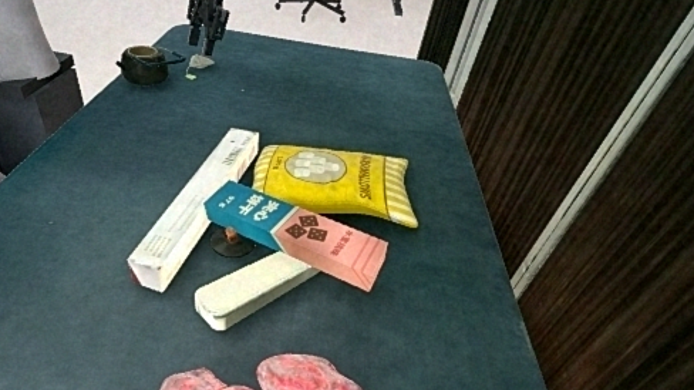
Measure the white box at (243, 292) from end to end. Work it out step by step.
True span ≈ 13.5 cm
Endpoints: (200, 314), (304, 263)
Span in the image = √((304 - 200)² + (314 - 263)²) = 116 px
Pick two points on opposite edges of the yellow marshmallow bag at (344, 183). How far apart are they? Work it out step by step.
True span ≈ 22.9 cm
Endpoints: (254, 170), (406, 192)
Span in the image = √((406 - 254)² + (192 - 170)²) = 154 px
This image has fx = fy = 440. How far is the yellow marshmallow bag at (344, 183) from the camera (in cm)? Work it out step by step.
Depth = focal length × true span / span in the image = 440 × 22.9 / 154 = 65.4 cm
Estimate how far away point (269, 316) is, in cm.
48.8
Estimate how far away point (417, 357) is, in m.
0.47
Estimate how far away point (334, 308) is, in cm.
50.8
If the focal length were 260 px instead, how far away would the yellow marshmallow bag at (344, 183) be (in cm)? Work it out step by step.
Depth = focal length × true span / span in the image = 260 × 22.9 / 154 = 38.7 cm
